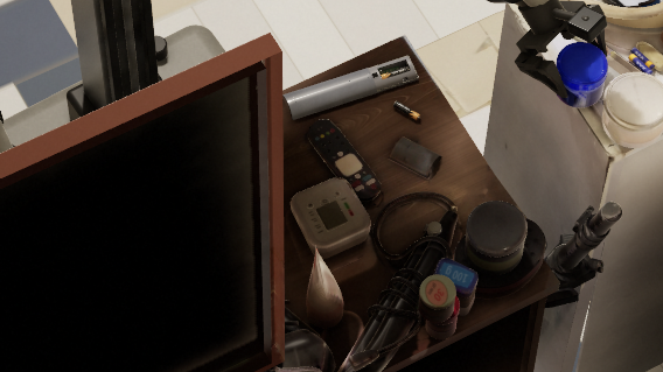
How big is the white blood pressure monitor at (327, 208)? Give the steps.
Real size ~ 10.8 cm
Opposite edges: (316, 185), (347, 248)
Size in the image = sqrt((347 - 316)**2 + (248 - 185)**2) = 70 px
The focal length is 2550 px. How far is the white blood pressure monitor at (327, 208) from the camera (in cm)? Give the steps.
Distance from the camera = focal length * real size / size in the image = 2550 * 10.8 / 70 = 393.4 cm
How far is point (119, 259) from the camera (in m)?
2.989
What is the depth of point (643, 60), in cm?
377.8
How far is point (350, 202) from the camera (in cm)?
372.4
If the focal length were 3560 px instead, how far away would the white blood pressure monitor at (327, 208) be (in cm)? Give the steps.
Distance from the camera = focal length * real size / size in the image = 3560 * 10.8 / 70 = 549.3 cm
